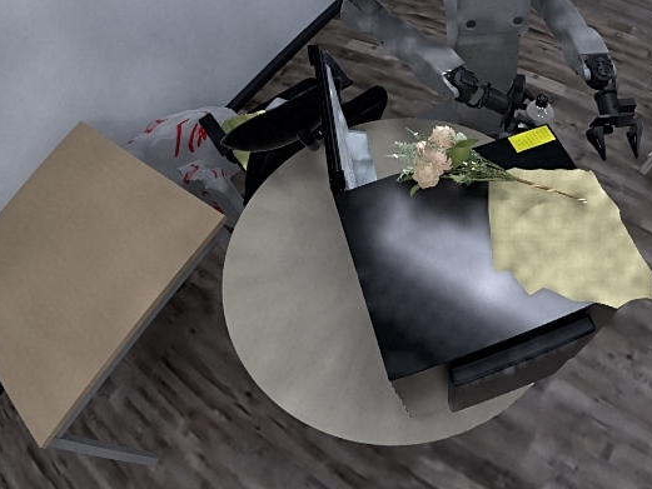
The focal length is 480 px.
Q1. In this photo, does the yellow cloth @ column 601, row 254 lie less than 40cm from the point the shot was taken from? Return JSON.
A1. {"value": false}

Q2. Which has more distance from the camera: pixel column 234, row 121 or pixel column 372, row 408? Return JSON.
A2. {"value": "pixel column 234, row 121"}

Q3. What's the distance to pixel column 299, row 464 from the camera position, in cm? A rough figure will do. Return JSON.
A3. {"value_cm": 175}

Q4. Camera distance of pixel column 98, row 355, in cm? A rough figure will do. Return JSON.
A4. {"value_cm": 137}

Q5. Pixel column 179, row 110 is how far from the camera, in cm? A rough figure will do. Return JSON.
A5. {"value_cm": 248}

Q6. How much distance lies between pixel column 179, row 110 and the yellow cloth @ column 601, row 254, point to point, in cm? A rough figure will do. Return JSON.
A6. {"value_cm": 234}

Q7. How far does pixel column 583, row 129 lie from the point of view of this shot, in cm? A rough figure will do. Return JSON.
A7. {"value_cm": 214}

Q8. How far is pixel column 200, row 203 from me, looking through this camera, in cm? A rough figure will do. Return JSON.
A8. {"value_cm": 156}

